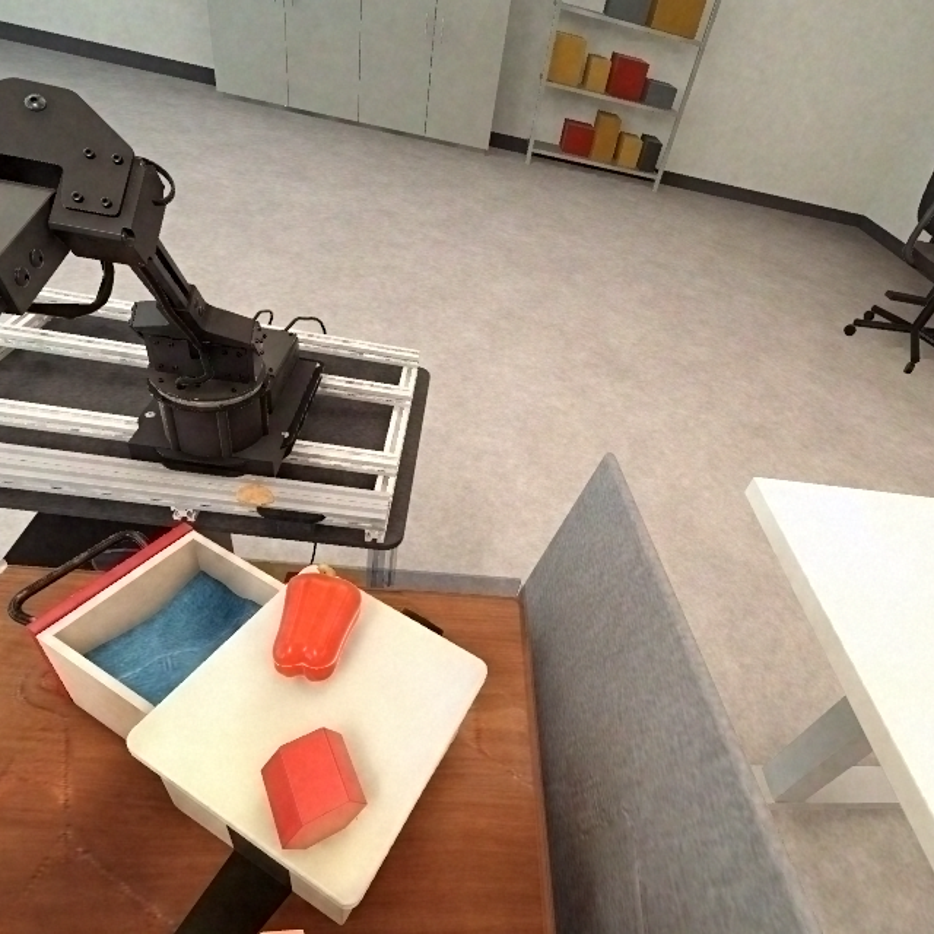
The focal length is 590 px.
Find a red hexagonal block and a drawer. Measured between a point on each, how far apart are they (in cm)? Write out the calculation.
Red hexagonal block: pixel (330, 785), depth ≈ 28.3 cm
Drawer: pixel (149, 577), depth ≈ 41.4 cm
Difference in the image plane ≈ 18.8 cm
Depth difference = 41.4 - 28.3 = 13.1 cm
Distance = √(difference in the image plane² + depth difference²) = √(18.8² + 13.1²) = 22.9 cm
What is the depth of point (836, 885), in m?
1.067
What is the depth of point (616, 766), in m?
0.422
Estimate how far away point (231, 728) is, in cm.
32.8
